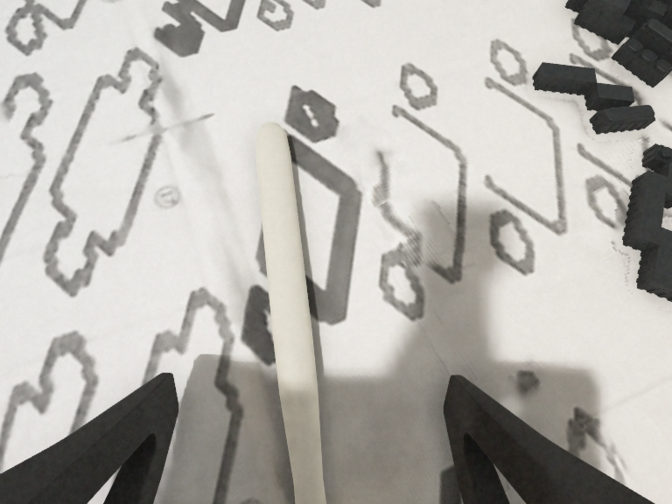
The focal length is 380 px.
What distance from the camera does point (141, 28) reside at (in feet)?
0.518

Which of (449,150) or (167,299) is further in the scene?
(449,150)

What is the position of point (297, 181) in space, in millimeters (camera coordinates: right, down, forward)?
(-14, -26, 139)

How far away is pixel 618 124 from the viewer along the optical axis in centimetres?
14.9

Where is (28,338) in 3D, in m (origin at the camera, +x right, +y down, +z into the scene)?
(-0.094, 0.026, 0.117)

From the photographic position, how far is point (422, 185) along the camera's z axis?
0.142 meters

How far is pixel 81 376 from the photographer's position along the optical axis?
0.114 m

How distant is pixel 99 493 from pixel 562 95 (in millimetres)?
215

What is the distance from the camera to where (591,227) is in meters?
0.141

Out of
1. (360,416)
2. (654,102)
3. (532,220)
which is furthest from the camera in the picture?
(654,102)

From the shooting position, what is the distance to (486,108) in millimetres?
155

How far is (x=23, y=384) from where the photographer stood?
113 millimetres

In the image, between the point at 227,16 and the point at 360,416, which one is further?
the point at 227,16

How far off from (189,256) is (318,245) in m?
0.043

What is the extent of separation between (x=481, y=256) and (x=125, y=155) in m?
0.133

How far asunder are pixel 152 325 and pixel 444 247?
0.101 m

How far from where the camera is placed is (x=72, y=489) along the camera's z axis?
63mm
